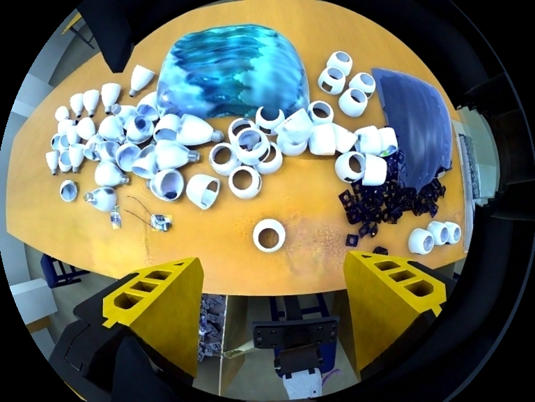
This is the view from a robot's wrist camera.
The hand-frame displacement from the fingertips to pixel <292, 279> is 52 millimeters right, 250 millimeters down and 199 millimeters forward.
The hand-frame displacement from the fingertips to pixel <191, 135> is 160 millimeters left, 42 millimeters up and 299 millimeters forward.
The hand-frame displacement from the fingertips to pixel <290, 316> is 58 millimeters right, 390 millimeters down and 182 millimeters forward.
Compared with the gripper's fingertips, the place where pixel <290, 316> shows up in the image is lower.
